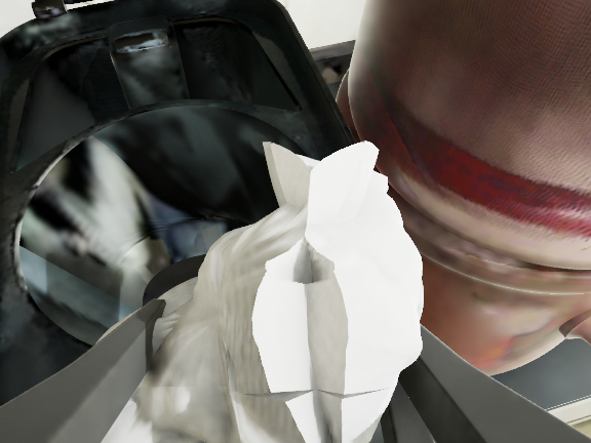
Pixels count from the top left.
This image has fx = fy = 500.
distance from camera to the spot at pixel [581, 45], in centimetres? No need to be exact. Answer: 15 centimetres
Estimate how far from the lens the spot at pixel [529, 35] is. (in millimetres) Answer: 156 millimetres
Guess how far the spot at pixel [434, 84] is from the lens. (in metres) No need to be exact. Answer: 0.19 metres
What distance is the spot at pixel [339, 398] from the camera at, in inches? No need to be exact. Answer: 3 inches
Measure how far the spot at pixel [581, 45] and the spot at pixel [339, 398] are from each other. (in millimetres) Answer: 135 millimetres
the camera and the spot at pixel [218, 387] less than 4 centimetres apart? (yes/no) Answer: no
